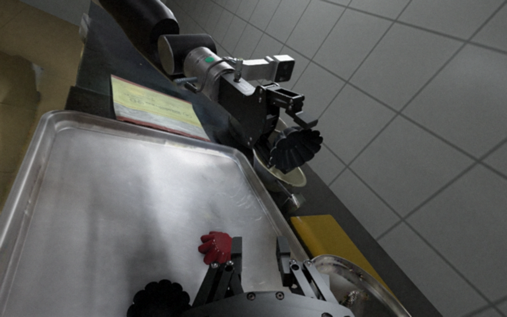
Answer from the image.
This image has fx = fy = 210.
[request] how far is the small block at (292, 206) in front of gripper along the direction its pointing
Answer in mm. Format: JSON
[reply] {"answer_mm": 303}
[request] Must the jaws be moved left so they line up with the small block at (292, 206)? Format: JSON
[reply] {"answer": false}
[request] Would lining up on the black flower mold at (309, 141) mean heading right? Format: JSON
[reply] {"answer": true}
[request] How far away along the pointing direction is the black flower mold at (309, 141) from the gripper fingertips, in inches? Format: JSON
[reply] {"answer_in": 4.3}
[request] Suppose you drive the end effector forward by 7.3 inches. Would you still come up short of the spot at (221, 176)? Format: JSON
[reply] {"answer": true}
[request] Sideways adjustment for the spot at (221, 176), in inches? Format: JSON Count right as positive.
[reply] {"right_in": -2.8}
